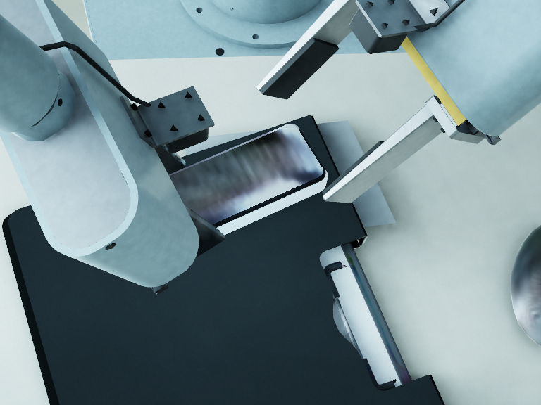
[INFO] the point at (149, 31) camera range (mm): 1276
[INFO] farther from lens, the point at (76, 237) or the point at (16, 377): point at (16, 377)
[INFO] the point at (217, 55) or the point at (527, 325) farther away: point at (217, 55)
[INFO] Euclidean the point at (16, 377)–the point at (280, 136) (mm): 243
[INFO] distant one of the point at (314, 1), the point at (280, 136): point at (314, 1)
